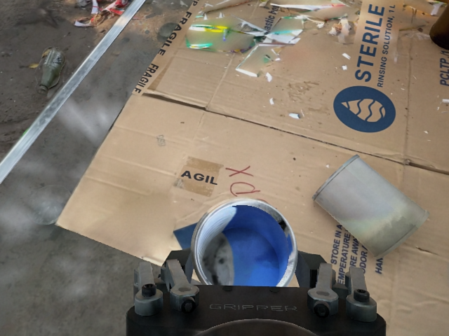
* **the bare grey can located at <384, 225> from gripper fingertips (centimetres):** 17.0
